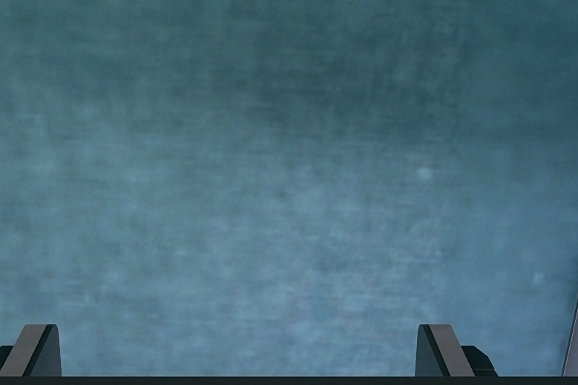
- Euclidean distance, fingertips → the point at (20, 252)? Measure in cm.
- 17.8 centimetres.
- Tell the distance of the fingers tips to the point at (268, 297). Measure in cm.
- 15.8 centimetres.
- I need the distance between the fingertips and the point at (251, 226). Measure in cm.
- 14.9 centimetres.
